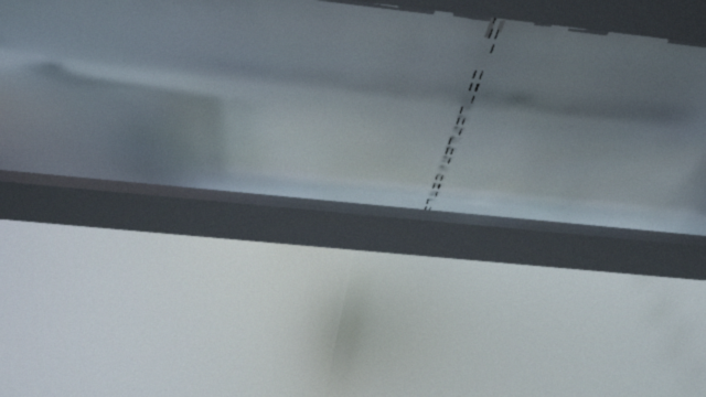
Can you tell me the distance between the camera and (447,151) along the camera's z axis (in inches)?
37.37
